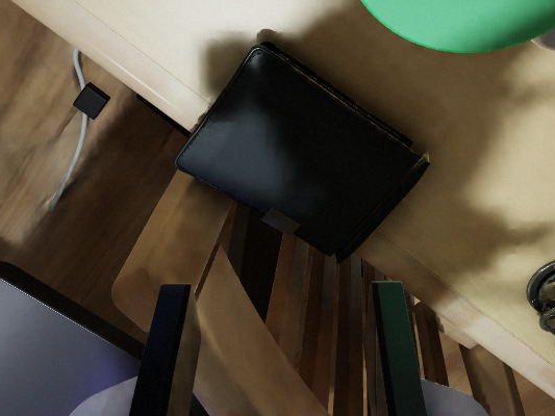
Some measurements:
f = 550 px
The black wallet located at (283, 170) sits 29 cm from the camera.
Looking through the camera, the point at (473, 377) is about 62 cm away.
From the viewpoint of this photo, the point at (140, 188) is 120 cm away.
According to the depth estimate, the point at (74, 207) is 122 cm from the camera.
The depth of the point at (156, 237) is 26 cm.
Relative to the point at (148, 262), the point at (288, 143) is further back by 4 cm.
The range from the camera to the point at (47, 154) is 116 cm.
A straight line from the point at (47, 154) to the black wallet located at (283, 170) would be 100 cm long.
